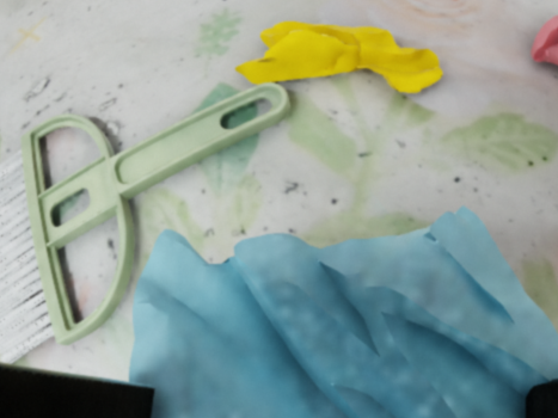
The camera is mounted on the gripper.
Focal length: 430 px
the light green hand brush at pixel (104, 183)/the light blue paper scrap at pixel (428, 361) closer to camera: The light blue paper scrap.
the point at (483, 237) vs the yellow paper scrap at pixel (306, 42) nearer: The point at (483, 237).
the point at (405, 239) depth: 6.3 cm.
deeper of the point at (92, 91) and the point at (206, 227): The point at (92, 91).
viewer distance to the point at (158, 306): 8.0 cm.
depth reading for the point at (138, 61): 20.4 cm.
depth of the point at (134, 43): 21.1 cm.
the light green hand brush at pixel (104, 183)–the light blue paper scrap at pixel (428, 361) distance: 15.1 cm.
